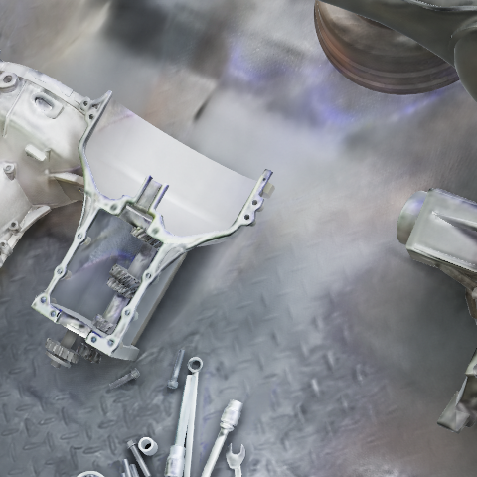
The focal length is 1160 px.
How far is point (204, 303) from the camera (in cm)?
153.3
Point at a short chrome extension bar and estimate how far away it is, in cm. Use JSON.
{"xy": [179, 460], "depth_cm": 144.7}
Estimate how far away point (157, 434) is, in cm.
148.8
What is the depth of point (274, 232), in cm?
153.8
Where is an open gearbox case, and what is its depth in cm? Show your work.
Pixel: (155, 174)
Endpoints: (67, 367), (179, 142)
Span in pixels = √((179 - 67)² + (367 - 142)²) = 251 px
True span ≈ 34.6 cm
Distance from the camera = focal length · true span / span in pixels = 1160 · 34.6 / 251 = 159.9 cm
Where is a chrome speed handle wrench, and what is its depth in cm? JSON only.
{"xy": [234, 414], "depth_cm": 144.5}
